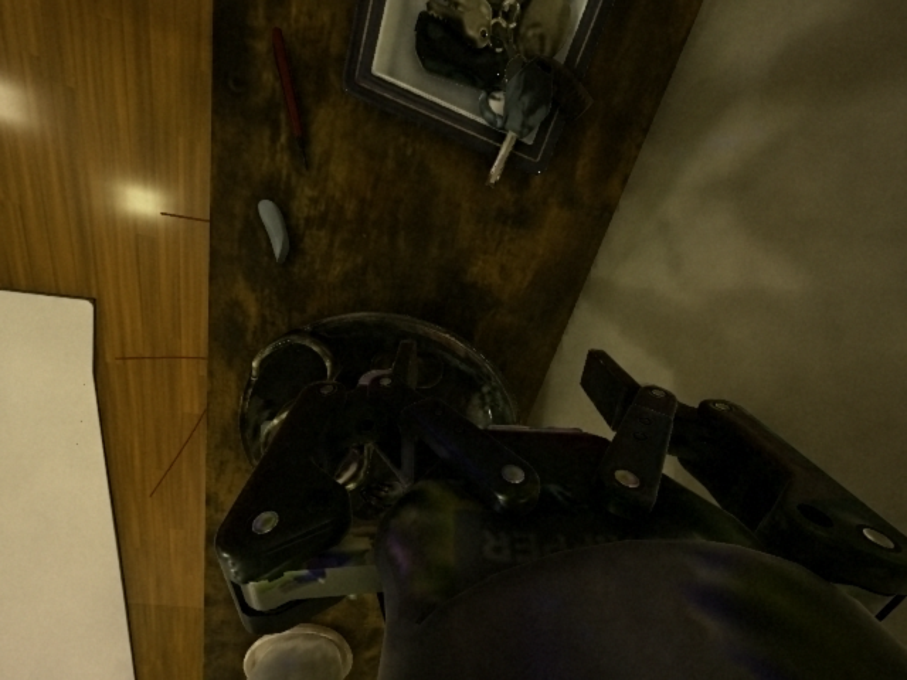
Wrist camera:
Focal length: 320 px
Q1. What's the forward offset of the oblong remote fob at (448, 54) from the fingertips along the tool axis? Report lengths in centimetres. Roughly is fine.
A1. 14 centimetres

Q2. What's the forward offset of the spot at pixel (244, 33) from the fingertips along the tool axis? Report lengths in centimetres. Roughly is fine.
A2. 15 centimetres

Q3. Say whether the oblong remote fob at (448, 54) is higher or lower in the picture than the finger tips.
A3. Higher

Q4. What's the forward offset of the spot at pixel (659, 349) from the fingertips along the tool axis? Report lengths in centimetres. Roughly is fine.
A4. 4 centimetres

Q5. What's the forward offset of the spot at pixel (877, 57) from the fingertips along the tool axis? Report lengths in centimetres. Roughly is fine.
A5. 2 centimetres

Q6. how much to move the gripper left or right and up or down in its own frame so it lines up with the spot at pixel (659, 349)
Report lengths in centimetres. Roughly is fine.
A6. 12 centimetres to the right and 2 centimetres down

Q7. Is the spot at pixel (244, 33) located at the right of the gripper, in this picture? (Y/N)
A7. N

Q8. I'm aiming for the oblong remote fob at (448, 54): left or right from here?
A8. Left

